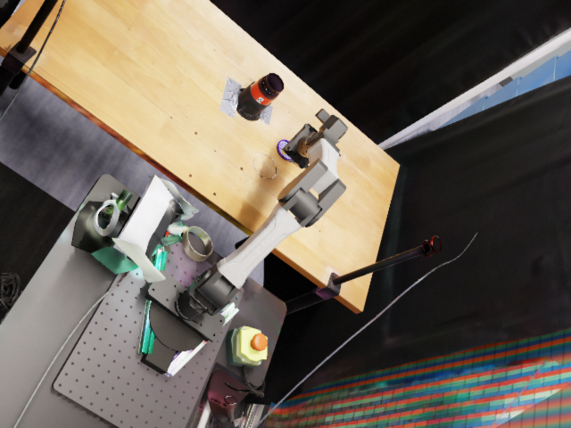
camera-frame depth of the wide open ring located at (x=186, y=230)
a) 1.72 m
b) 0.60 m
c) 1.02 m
a) 1.72 m
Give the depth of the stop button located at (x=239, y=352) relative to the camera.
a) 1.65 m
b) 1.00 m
a) 1.65 m
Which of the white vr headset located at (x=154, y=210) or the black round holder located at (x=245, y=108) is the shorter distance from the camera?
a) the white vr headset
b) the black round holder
a) the white vr headset
